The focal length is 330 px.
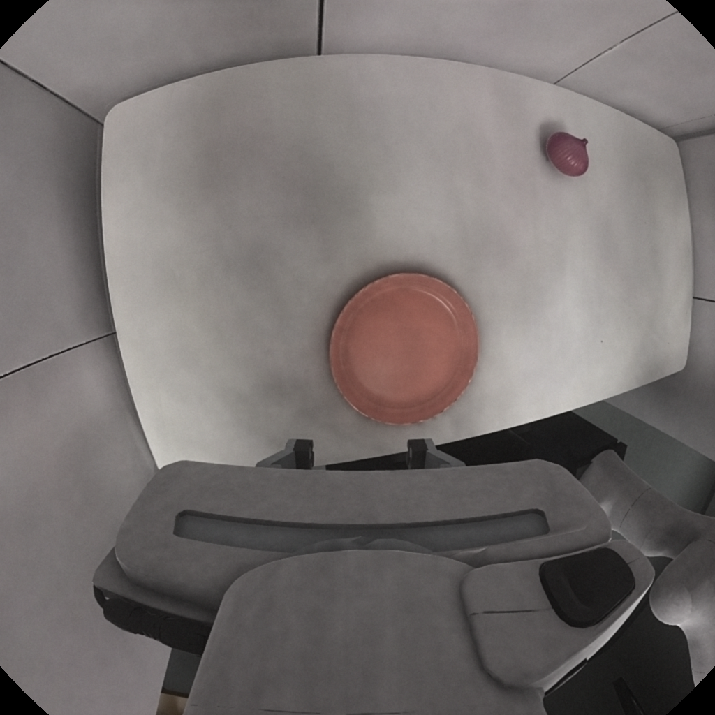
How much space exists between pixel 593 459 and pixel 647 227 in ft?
1.616

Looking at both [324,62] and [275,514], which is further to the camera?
[324,62]

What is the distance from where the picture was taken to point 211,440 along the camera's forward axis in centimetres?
42.9

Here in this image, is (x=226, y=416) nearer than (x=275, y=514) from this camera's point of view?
No

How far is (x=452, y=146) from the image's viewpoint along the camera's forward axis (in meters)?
0.370

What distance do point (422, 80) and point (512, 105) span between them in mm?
149

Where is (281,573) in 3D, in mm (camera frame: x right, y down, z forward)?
(-17, 49, 61)

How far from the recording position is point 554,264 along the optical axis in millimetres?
430

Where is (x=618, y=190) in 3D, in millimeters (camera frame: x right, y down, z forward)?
(486, -311, 411)

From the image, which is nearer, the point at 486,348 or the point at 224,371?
the point at 224,371

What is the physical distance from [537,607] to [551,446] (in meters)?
0.717

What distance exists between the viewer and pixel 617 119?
37.4cm

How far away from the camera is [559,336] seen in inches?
18.13

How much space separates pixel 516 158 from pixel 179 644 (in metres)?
0.579

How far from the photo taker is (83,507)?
0.253m

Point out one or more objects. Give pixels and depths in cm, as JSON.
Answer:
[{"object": "onion", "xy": [564, 155], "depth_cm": 33.6}, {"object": "pink plate", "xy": [381, 340], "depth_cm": 42.0}]

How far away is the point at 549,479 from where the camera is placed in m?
0.123

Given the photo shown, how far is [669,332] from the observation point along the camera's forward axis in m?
0.506
